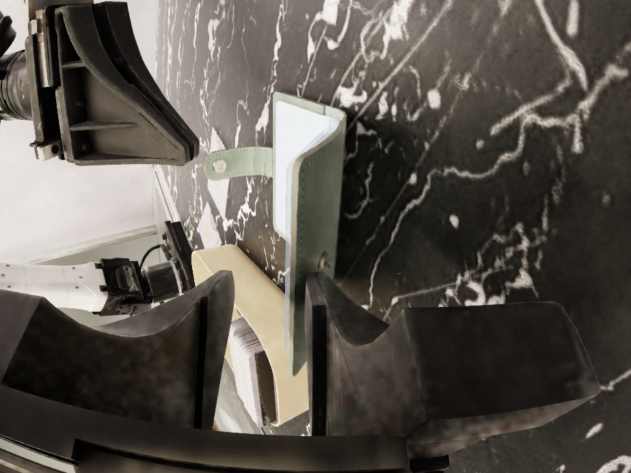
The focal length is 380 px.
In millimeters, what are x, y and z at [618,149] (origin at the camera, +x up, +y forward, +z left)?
(23, 85, -88)

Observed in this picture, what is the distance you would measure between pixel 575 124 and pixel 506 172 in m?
0.03

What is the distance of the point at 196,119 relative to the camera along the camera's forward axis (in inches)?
16.01

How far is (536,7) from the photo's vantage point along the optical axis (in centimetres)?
9.1

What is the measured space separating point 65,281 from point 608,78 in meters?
0.58

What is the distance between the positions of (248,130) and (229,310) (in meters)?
0.19

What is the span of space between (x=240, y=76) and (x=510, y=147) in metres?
0.23

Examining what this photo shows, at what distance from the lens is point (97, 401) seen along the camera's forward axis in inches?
1.91

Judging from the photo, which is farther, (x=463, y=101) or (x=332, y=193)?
(x=332, y=193)

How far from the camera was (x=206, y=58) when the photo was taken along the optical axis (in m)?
0.34

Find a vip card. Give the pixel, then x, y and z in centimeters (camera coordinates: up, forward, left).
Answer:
(206, 234), at (0.1, 47.7, 14.0)

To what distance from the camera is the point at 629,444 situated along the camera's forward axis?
0.09 m

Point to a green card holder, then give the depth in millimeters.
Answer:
(312, 190), 131 millimeters

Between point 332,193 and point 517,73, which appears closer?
point 517,73

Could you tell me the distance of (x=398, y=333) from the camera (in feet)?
0.13

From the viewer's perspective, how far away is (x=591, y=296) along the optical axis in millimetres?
102

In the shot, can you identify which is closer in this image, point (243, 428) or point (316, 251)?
point (316, 251)

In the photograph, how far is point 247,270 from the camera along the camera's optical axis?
32.8 cm

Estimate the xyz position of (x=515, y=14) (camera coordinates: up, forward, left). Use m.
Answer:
(0.070, 0.098, -0.067)
